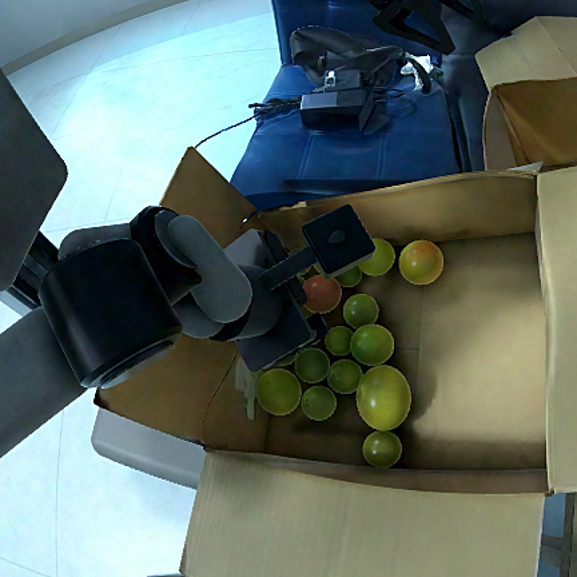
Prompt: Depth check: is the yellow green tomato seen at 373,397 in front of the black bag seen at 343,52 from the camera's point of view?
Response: Yes.

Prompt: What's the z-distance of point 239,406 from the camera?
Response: 45.5 centimeters.

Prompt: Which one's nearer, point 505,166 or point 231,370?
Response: Point 231,370.

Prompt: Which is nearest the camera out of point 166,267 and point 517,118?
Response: Point 166,267.

